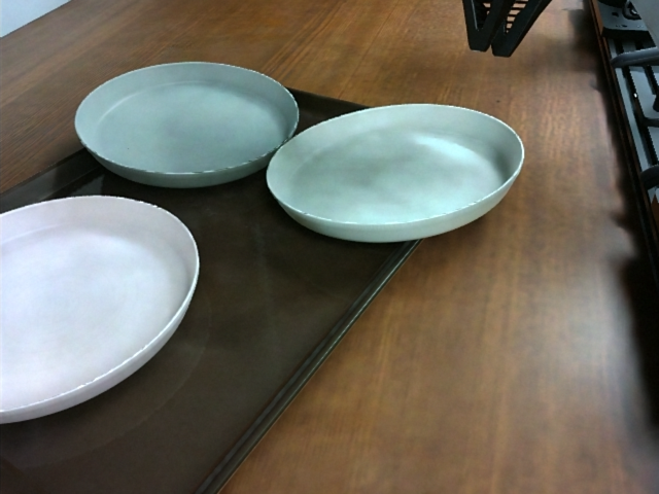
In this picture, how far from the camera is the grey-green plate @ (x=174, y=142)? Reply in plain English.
Roughly 503 mm from the viewpoint.

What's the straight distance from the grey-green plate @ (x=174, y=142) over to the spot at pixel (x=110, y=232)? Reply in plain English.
roughly 116 mm

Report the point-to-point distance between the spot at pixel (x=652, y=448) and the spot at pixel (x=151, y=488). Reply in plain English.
About 234 mm apart.

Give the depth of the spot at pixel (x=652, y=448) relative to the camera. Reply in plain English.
I'd estimate 279 mm.

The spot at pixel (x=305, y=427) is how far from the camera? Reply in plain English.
296 mm or so.

